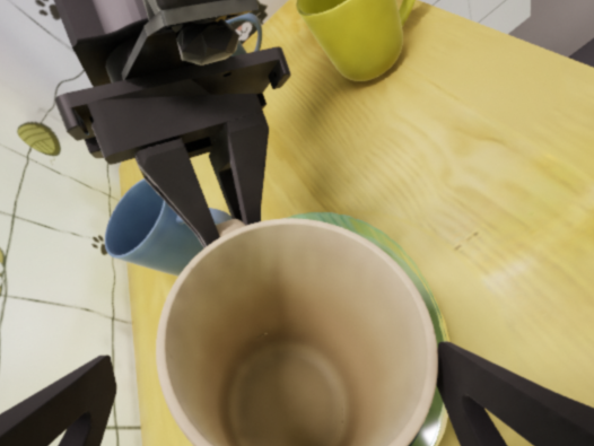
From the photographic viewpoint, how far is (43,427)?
6.9cm

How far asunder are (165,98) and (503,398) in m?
0.149

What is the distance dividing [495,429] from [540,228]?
0.191m

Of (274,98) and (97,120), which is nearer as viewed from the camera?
(97,120)

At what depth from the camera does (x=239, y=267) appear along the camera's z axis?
146 millimetres

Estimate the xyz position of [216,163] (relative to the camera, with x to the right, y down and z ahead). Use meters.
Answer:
(-0.047, -0.035, 0.191)

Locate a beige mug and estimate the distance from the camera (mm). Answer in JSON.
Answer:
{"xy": [328, 338], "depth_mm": 188}

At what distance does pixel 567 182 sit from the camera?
24.2 cm

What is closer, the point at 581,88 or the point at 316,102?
the point at 581,88

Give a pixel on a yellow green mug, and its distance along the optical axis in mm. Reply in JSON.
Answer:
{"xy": [352, 14], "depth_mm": 296}

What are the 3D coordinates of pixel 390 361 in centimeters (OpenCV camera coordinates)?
(3.6, 5.5, 13.7)

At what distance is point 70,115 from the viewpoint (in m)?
0.123

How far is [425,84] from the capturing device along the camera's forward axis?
0.337 m

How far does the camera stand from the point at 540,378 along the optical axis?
0.681ft

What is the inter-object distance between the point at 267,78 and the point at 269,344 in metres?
0.150

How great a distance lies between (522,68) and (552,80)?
2.8 centimetres

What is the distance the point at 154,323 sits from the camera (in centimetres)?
38.8

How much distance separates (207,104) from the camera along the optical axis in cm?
14.4

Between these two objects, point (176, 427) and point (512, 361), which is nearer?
point (512, 361)
